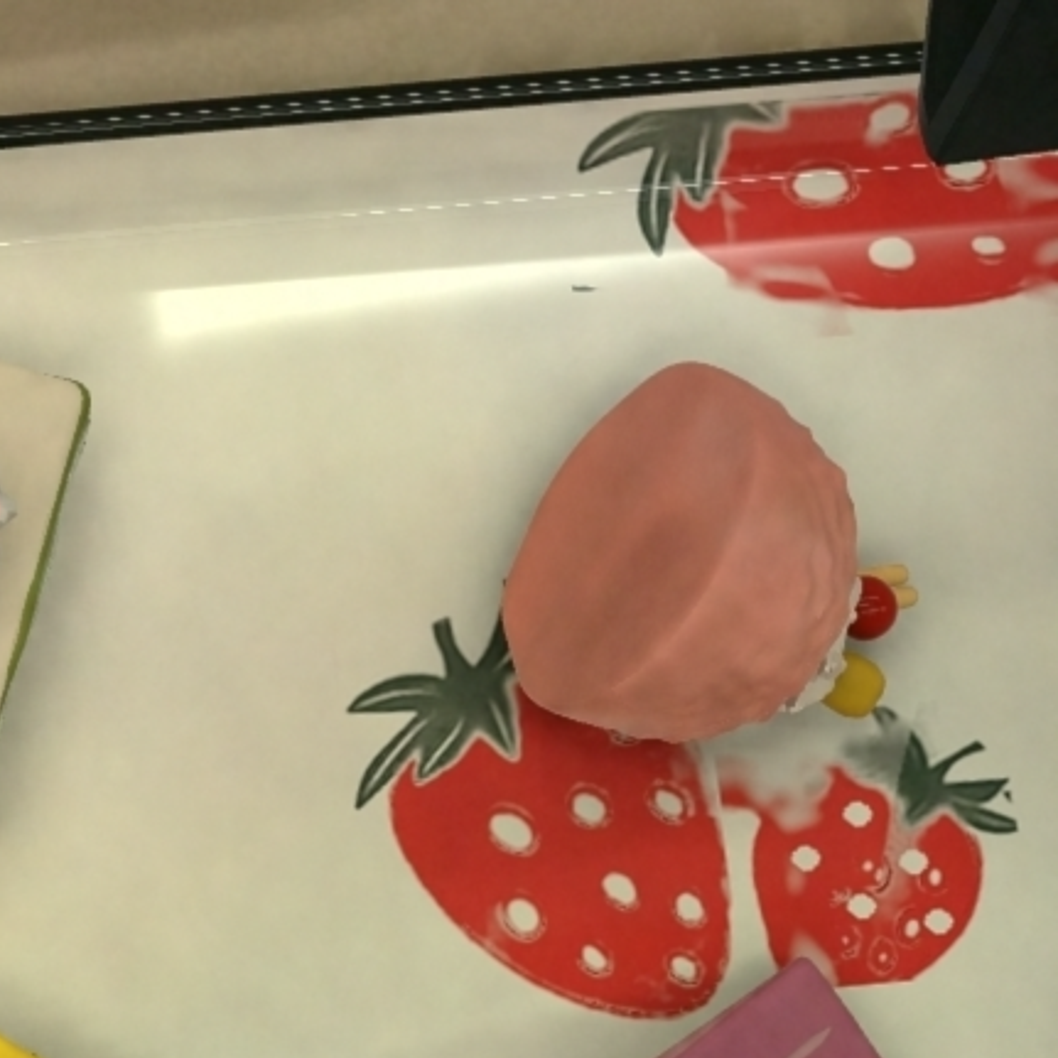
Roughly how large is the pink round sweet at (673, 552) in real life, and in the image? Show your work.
Actual span ≈ 5.5 cm
Endpoints: (538, 503), (888, 632)
Span in pixels = √((888 − 538)² + (632 − 503)²) = 373 px
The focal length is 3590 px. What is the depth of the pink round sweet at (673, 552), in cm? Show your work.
Distance from the camera = focal length × actual span / span in pixels = 3590 × 5.5 / 373 = 52.9 cm
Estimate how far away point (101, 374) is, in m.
0.556
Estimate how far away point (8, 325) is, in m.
0.556
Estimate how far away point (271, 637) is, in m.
0.548
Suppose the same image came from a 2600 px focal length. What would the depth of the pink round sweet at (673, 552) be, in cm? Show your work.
Distance from the camera = focal length × actual span / span in pixels = 2600 × 5.5 / 373 = 38.3 cm
